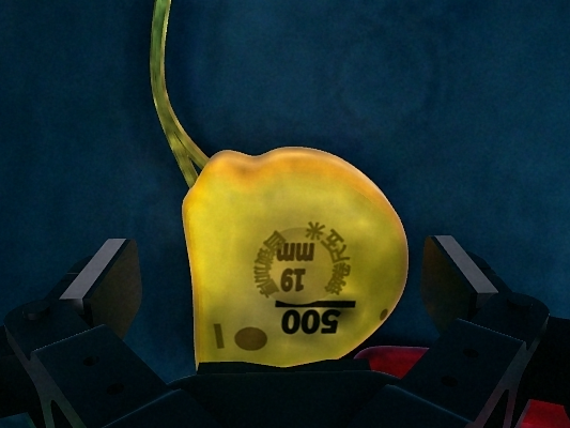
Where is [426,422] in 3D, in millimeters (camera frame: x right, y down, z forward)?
(18, 27, 63)

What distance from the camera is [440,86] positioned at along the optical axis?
6.36 inches

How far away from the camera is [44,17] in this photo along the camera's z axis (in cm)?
15.4

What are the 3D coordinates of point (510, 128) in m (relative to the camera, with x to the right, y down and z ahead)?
(0.077, -0.029, 0.166)

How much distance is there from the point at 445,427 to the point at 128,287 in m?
0.10

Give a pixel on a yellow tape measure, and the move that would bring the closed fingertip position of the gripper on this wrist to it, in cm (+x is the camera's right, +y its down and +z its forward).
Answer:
[279, 300], offset (-0.1, 1.2, -1.0)

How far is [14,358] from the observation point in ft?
0.33

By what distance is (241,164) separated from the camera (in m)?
0.14

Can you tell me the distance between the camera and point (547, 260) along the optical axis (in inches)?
7.22

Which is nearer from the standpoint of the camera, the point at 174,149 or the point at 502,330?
the point at 502,330

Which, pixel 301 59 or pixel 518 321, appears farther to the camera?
pixel 301 59

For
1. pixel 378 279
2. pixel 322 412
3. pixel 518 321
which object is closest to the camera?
pixel 322 412

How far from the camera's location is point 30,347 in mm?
93

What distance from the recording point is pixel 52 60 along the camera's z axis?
158 millimetres

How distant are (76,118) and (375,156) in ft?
0.33

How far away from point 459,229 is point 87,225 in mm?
133

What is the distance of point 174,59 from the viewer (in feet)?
0.52

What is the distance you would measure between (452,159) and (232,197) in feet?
0.27
